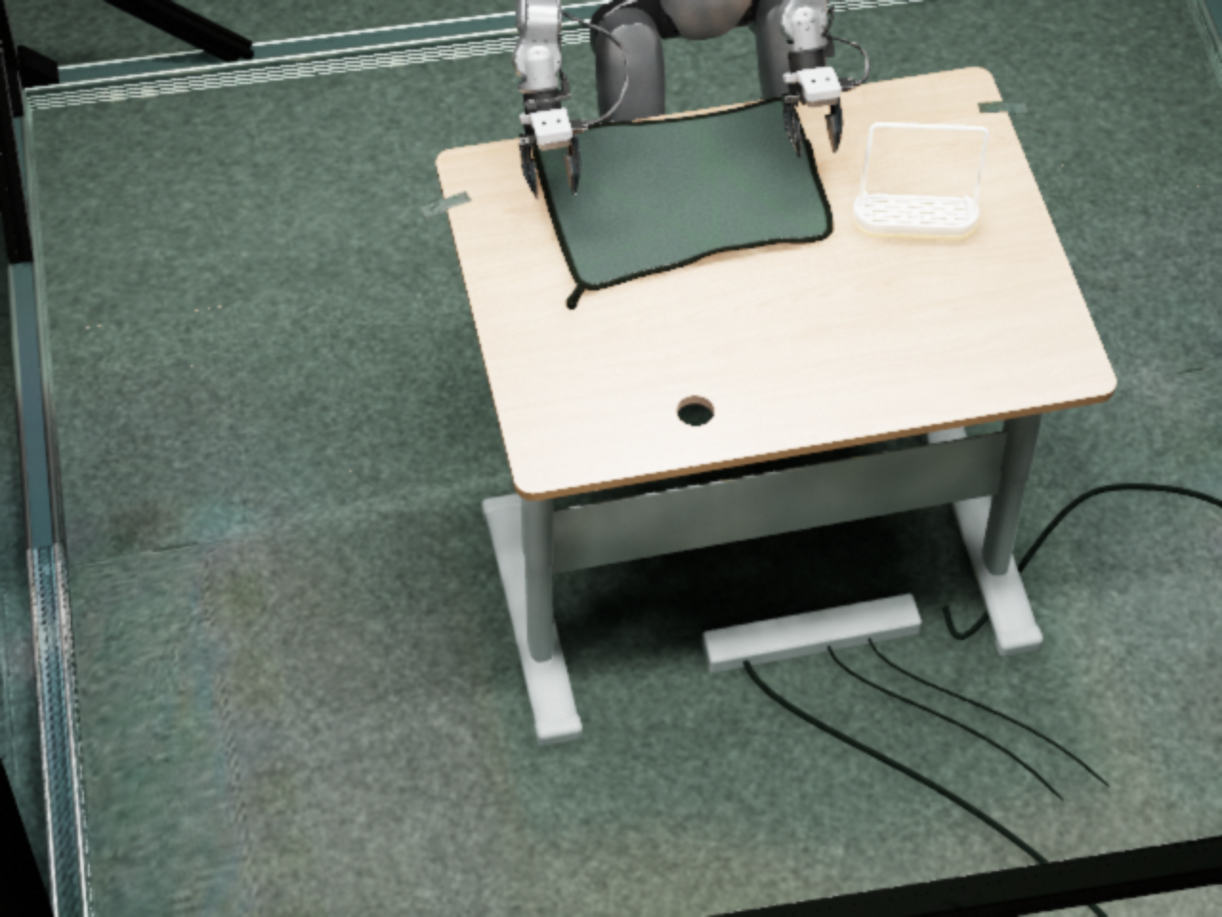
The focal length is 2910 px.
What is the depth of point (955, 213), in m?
3.921
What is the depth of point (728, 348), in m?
3.795
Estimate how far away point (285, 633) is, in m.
4.298
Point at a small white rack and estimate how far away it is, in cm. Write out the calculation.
Pixel: (940, 218)
Edge pixels: (861, 178), (980, 184)
Size in pixels = sqrt((980 - 861)^2 + (184 - 178)^2) = 119 px
Physical size ≈ 15.9 cm
Distance = focal length * physical size / size in pixels = 2910 * 15.9 / 119 = 388.8 cm
